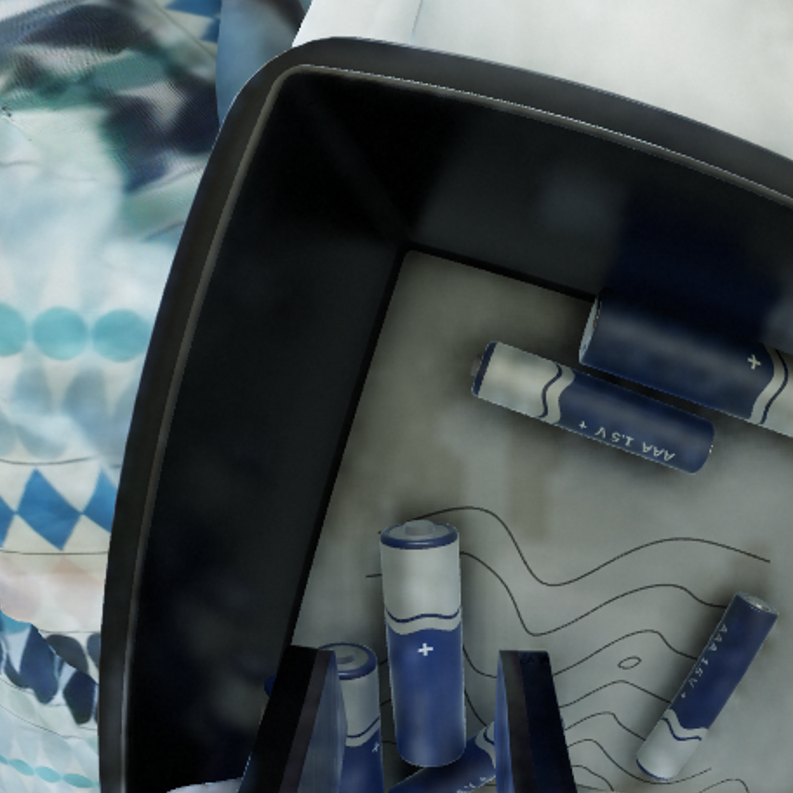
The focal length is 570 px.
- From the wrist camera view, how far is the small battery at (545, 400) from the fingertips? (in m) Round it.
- The gap is 0.05 m.
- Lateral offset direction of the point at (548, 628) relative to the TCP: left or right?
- Right, as far as I can tell.
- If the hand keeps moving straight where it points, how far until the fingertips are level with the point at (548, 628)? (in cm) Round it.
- The point at (548, 628) is 2 cm ahead.
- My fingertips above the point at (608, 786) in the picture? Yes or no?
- Yes.
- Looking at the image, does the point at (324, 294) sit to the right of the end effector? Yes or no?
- No.
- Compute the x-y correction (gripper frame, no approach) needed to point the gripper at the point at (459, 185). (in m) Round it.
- To center the point at (459, 185) on the tool axis, the gripper moves 0.01 m to the right and 0.07 m up.
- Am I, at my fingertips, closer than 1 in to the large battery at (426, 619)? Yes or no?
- Yes.
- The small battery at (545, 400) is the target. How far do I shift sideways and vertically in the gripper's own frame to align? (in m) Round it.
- You'd move 0.02 m to the right and 0.04 m up.
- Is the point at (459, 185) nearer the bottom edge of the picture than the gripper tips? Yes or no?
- No.
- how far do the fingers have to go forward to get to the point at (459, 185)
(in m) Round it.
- Still 0.02 m.
